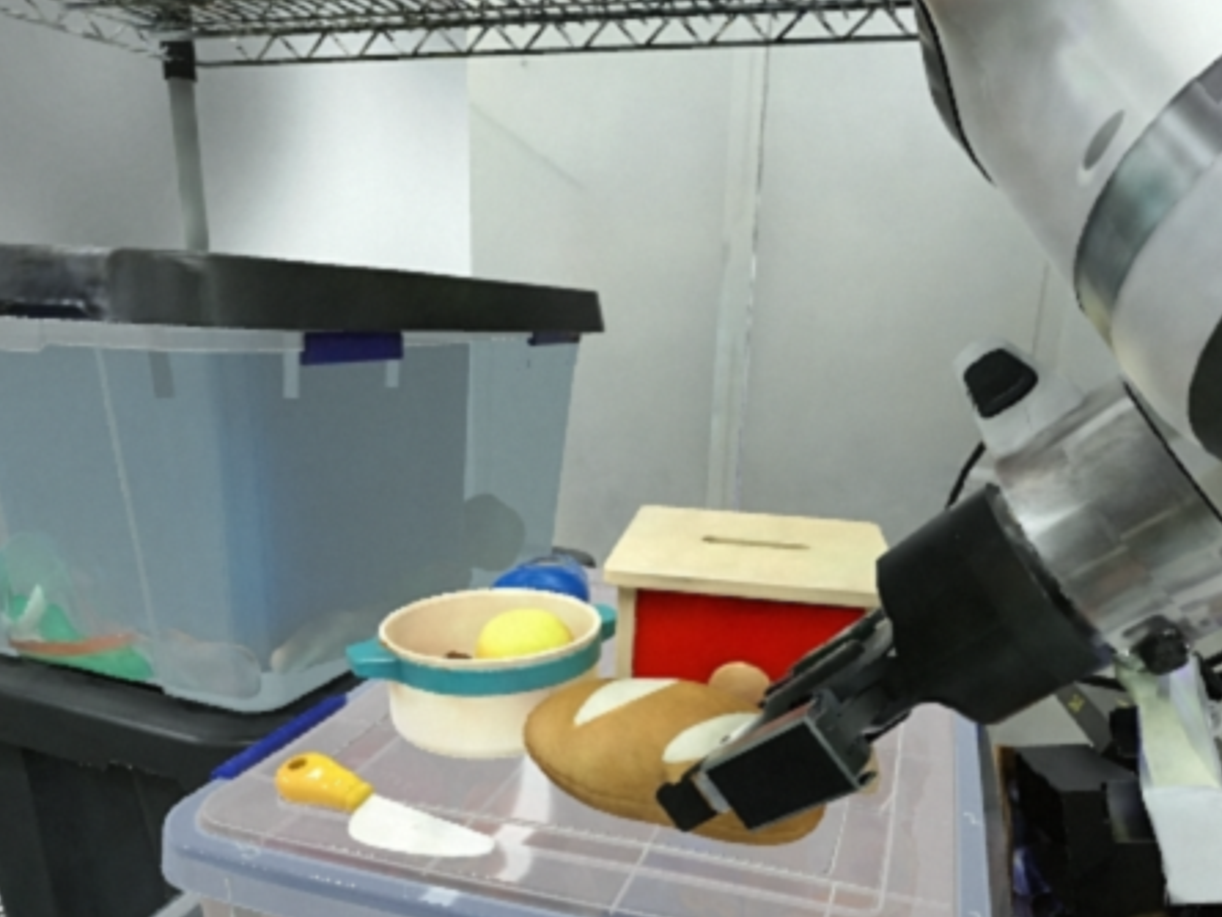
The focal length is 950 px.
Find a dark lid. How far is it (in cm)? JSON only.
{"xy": [451, 297], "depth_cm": 71.4}
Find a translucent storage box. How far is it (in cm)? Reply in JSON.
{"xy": [171, 534], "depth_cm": 61.0}
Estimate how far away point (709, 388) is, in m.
1.516
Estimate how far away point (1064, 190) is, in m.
0.229
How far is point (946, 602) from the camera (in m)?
0.314
